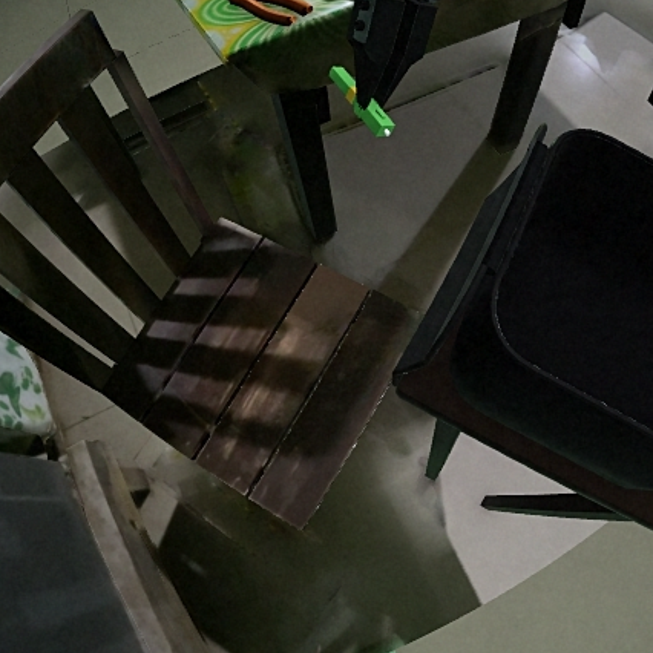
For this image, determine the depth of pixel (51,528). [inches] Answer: Estimated at 23.2 in.
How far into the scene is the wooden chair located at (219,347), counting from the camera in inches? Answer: It's about 27.4 in away.
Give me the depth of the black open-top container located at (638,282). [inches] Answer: Close to 13.1 in.
